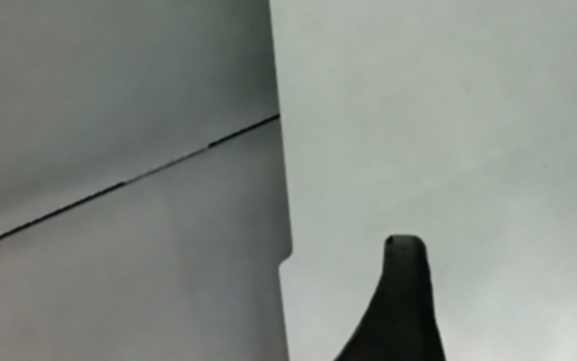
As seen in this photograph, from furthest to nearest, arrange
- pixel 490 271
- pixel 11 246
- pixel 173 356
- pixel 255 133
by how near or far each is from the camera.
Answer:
pixel 173 356 > pixel 255 133 > pixel 11 246 > pixel 490 271

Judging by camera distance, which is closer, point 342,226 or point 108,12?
point 108,12

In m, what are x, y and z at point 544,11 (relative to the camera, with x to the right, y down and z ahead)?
(0.109, -0.072, 0.255)

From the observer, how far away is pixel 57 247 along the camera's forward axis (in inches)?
19.63

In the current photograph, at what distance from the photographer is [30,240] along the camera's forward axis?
48.3cm

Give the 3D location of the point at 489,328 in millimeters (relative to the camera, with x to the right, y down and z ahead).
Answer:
(126, 93, 381)

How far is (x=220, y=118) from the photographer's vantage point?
530 millimetres

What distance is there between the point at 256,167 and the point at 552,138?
338mm

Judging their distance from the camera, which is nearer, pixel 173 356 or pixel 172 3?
pixel 172 3

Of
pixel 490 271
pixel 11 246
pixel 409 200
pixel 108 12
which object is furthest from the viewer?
pixel 11 246

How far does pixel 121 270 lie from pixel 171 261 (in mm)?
45

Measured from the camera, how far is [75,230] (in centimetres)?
50.1

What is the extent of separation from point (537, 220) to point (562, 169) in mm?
38

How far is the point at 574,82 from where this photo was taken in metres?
0.256

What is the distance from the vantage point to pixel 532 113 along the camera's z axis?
283mm

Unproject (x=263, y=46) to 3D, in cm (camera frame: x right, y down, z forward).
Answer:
(-1.9, -11.1, 52.0)

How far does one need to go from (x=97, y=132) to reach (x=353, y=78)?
197 mm

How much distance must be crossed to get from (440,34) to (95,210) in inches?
12.22

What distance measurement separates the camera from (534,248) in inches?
12.54

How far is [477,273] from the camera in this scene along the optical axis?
1.207ft

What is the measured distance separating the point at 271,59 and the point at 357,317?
0.230 meters

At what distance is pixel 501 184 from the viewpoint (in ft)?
1.048

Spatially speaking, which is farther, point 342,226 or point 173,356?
point 173,356
